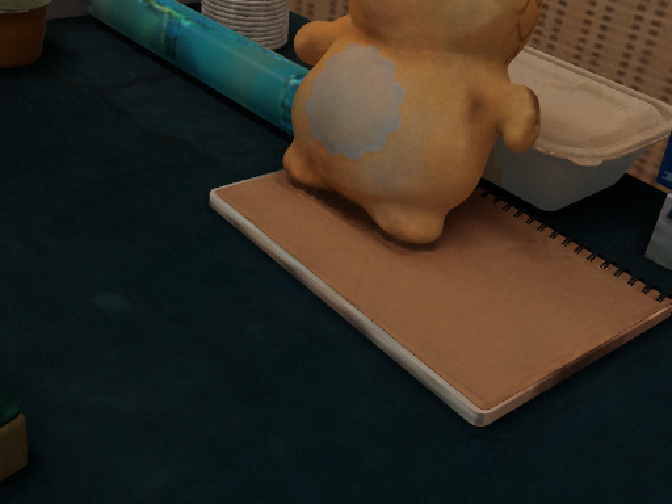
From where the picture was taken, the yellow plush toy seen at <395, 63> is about 17 inches away.
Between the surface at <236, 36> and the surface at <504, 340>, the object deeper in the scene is the surface at <236, 36>.
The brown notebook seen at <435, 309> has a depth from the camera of 16 inches.
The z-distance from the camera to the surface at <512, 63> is 23 inches.
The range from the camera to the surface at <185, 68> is 25 inches.
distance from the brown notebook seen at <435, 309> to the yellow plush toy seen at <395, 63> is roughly 5 inches
